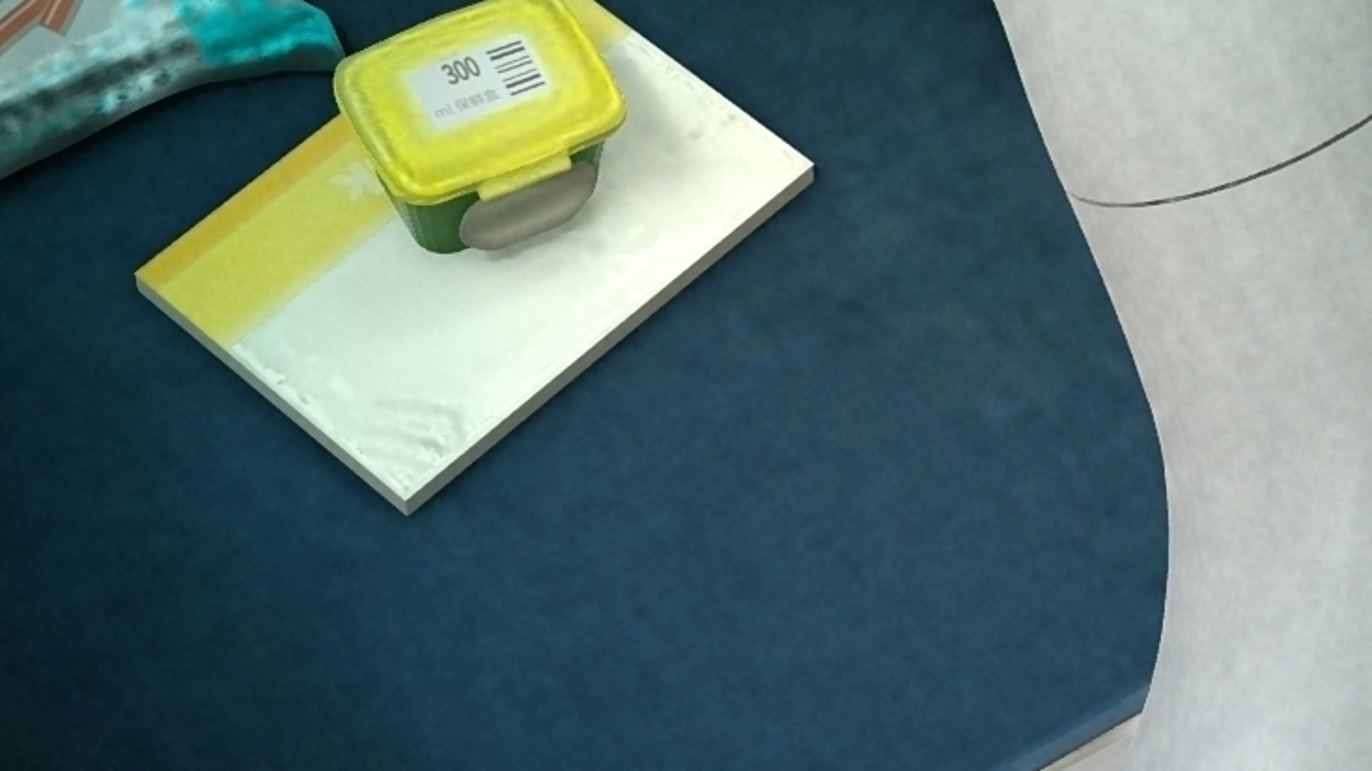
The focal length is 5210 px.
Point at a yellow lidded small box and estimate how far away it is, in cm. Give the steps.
Position in the image: (501, 109)
Edges: (379, 179), (606, 65)
Size in pixels = √((606 − 379)² + (179 − 65)²) = 254 px
True size ≈ 9.5 cm
Distance from the camera = focal length × true size / size in pixels = 5210 × 9.5 / 254 = 194.9 cm
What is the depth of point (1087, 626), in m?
1.87
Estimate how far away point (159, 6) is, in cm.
197.8
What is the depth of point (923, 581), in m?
1.88
